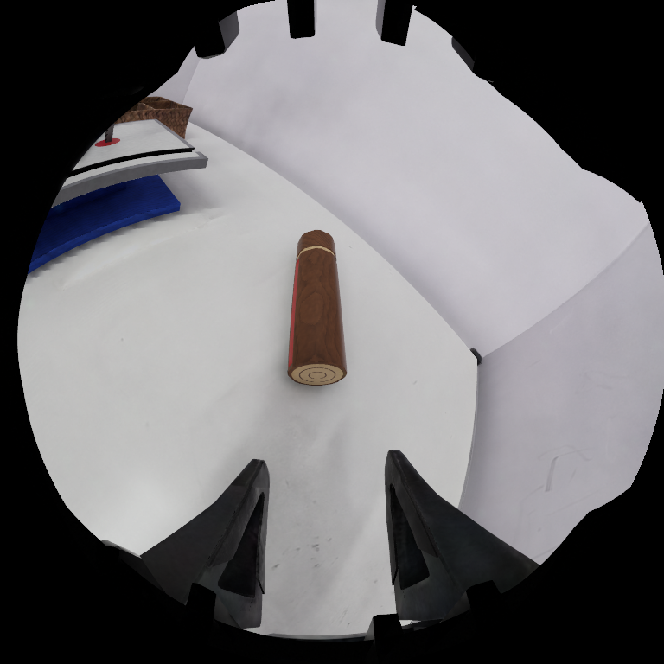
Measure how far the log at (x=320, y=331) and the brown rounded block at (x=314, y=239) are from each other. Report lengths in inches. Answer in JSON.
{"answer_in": 4.8}
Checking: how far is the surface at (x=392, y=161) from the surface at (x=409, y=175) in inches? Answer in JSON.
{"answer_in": 1.6}
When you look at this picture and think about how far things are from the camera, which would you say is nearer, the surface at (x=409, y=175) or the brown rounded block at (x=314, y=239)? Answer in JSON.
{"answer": "brown rounded block at (x=314, y=239)"}
